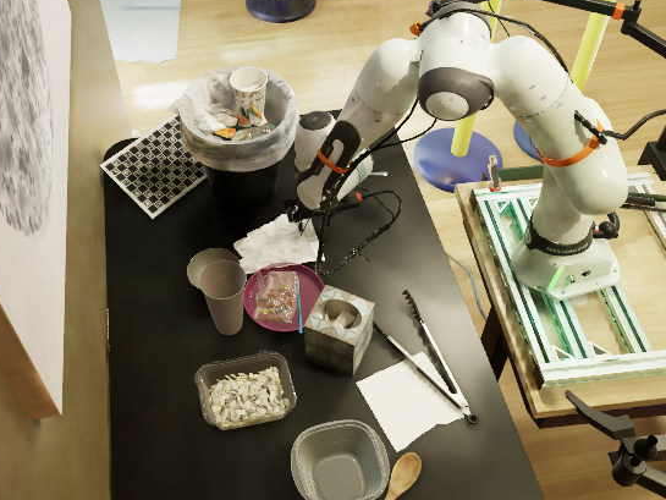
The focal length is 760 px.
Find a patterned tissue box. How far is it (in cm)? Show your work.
Location: (343, 351)
Edge pixels: (323, 365), (353, 294)
Span in the image = √((353 - 323)² + (365 - 294)²) = 77 px
True span ≈ 16.8 cm
Depth = focal length · true span / span in the image = 760 · 16.8 / 77 = 165.8 cm
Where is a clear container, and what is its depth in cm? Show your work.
Location: (208, 379)
Edge pixels: (200, 401), (292, 380)
Span in the image = √((292 - 200)² + (401 - 380)²) = 94 px
True span ≈ 18.7 cm
Depth = focal length · true span / span in the image = 760 · 18.7 / 94 = 151.2 cm
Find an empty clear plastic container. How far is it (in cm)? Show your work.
Location: (333, 457)
Edge pixels: (291, 459), (388, 459)
Span in the image = 388 - 291 = 97 px
True span ≈ 18.0 cm
Depth = focal length · true span / span in the image = 760 · 18.0 / 97 = 141.0 cm
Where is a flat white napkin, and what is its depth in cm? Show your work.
Location: (414, 402)
Edge pixels: (391, 366), (427, 430)
Span in the image = √((427 - 391)² + (430 - 366)²) = 73 px
True span ≈ 15.2 cm
Depth = focal length · true span / span in the image = 760 · 15.2 / 73 = 158.2 cm
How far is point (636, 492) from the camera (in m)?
2.137
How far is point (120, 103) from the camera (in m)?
2.704
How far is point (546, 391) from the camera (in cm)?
150.1
